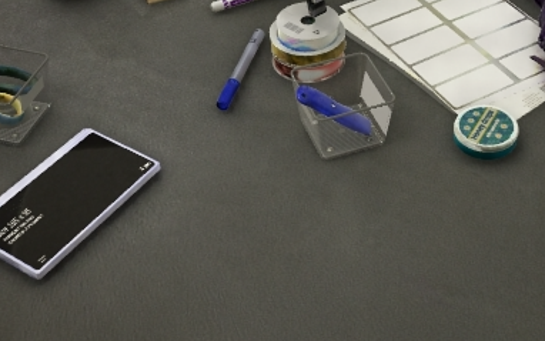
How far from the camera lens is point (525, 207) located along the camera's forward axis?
1047mm

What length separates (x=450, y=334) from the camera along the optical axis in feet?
3.066

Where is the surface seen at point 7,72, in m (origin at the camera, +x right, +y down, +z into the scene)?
(-0.323, -0.121, 1.172)

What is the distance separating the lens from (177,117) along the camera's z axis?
118.2 centimetres

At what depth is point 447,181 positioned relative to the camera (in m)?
1.082

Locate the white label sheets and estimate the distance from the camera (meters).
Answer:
[461, 50], 1.247 meters

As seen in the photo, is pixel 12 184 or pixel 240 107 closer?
pixel 12 184

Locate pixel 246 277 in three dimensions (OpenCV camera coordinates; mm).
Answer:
(-27, 112, 1000)

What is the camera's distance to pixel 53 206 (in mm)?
1063

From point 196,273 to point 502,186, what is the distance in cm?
36.3

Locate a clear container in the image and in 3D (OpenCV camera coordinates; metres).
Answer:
(3, 121), at (-0.313, -0.058, 1.122)

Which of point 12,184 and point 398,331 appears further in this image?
point 12,184

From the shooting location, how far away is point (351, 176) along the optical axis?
1095 mm

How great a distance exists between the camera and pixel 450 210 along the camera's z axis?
3.445ft

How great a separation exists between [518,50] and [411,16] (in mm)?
161

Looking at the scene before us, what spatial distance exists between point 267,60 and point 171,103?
0.478ft

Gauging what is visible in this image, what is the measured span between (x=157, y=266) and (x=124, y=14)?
1.537ft

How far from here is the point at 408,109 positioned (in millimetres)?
1173

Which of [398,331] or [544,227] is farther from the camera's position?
[544,227]
